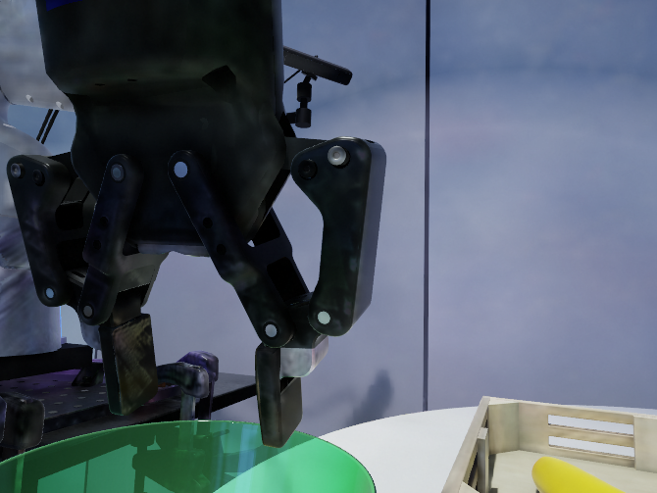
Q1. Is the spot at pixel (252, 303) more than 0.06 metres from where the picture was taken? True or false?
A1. True.

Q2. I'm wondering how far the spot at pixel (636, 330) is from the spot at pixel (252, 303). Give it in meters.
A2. Approx. 1.226 metres.

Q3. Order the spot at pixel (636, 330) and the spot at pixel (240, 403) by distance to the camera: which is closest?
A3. The spot at pixel (636, 330).

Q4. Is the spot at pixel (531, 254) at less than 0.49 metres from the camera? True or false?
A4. False.

